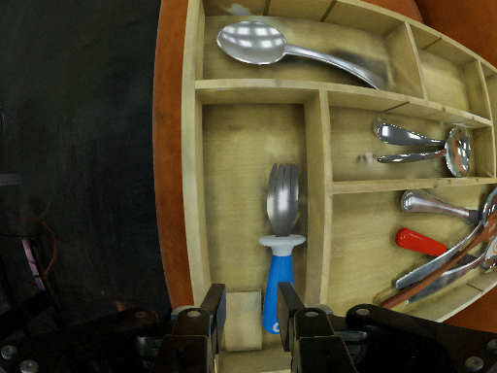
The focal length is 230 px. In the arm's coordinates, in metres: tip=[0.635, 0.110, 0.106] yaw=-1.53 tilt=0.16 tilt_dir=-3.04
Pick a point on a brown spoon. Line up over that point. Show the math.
Brown spoon: at (491, 224)
Going straight down, the gripper lands at: (251, 265)
Gap right in the image ≈ 0.311 m
Gap up in the image ≈ 0.007 m
Image right, in the arm's axes = (cos(yaw), sin(yaw)) = (cos(-1.53), sin(-1.53)) = (0.041, -0.999)
Image up, in the arm's axes = (-sin(yaw), cos(yaw)) = (0.999, 0.041)
Move = gap right × image right + gap up × image up = 0.311 × (0.041, -0.999) + 0.007 × (0.999, 0.041) = (0.020, -0.310) m
Goal = tip + move = (0.635, 0.110) + (0.020, -0.310) = (0.655, -0.200) m
Length of the move = √(0.020² + (-0.310)²) = 0.311 m
Lined up already (within 0.02 m)? 0.311 ≥ 0.02, so no
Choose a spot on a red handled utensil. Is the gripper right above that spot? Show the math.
Red handled utensil: at (414, 239)
Going straight down, the gripper lands at: (251, 265)
Gap right in the image ≈ 0.145 m
Gap up in the image ≈ 0.011 m
Image right, in the arm's axes = (cos(yaw), sin(yaw)) = (cos(-1.53), sin(-1.53)) = (0.041, -0.999)
Image up, in the arm's axes = (-sin(yaw), cos(yaw)) = (0.999, 0.041)
Move = gap right × image right + gap up × image up = 0.145 × (0.041, -0.999) + 0.011 × (0.999, 0.041) = (0.017, -0.144) m
Goal = tip + move = (0.635, 0.110) + (0.017, -0.144) = (0.652, -0.034) m
Length of the move = √(0.017² + (-0.144)²) = 0.145 m
Lined up (within 0.02 m)? 0.145 ≥ 0.02, so no
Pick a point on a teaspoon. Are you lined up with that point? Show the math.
Teaspoon: at (413, 138)
Going straight down, the gripper lands at: (251, 265)
Gap right in the image ≈ 0.141 m
Gap up in the image ≈ 0.099 m
Image right, in the arm's axes = (cos(yaw), sin(yaw)) = (cos(-1.53), sin(-1.53)) = (0.041, -0.999)
Image up, in the arm's axes = (-sin(yaw), cos(yaw)) = (0.999, 0.041)
Move = gap right × image right + gap up × image up = 0.141 × (0.041, -0.999) + 0.099 × (0.999, 0.041) = (0.105, -0.137) m
Goal = tip + move = (0.635, 0.110) + (0.105, -0.137) = (0.740, -0.027) m
Length of the move = √(0.105² + (-0.137)²) = 0.173 m
Lined up (within 0.02 m)? 0.173 ≥ 0.02, so no
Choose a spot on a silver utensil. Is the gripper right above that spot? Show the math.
Silver utensil: at (412, 205)
Going straight down, the gripper lands at: (251, 265)
Gap right in the image ≈ 0.138 m
Gap up in the image ≈ 0.041 m
Image right, in the arm's axes = (cos(yaw), sin(yaw)) = (cos(-1.53), sin(-1.53)) = (0.041, -0.999)
Image up, in the arm's axes = (-sin(yaw), cos(yaw)) = (0.999, 0.041)
Move = gap right × image right + gap up × image up = 0.138 × (0.041, -0.999) + 0.041 × (0.999, 0.041) = (0.047, -0.136) m
Goal = tip + move = (0.635, 0.110) + (0.047, -0.136) = (0.682, -0.026) m
Length of the move = √(0.047² + (-0.136)²) = 0.144 m
Lined up (within 0.02 m)? 0.144 ≥ 0.02, so no
